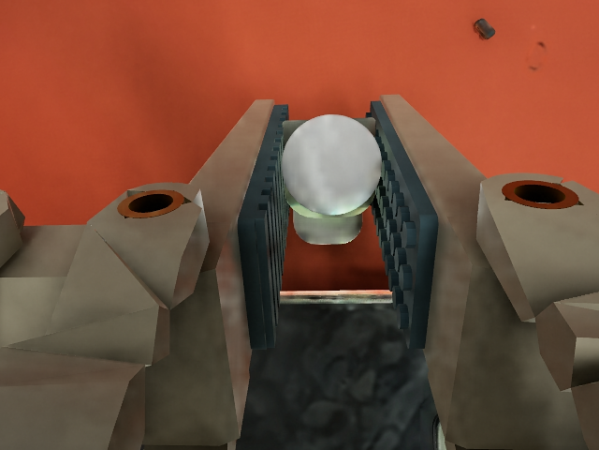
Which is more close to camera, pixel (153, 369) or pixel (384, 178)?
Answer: That would be pixel (153, 369).
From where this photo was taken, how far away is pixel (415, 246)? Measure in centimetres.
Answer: 5.5 centimetres, roughly.
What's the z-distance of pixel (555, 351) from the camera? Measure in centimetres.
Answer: The depth is 2.8 centimetres.
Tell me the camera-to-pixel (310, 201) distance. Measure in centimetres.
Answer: 7.1 centimetres.
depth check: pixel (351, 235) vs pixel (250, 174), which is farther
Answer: Pixel (351, 235) is farther.
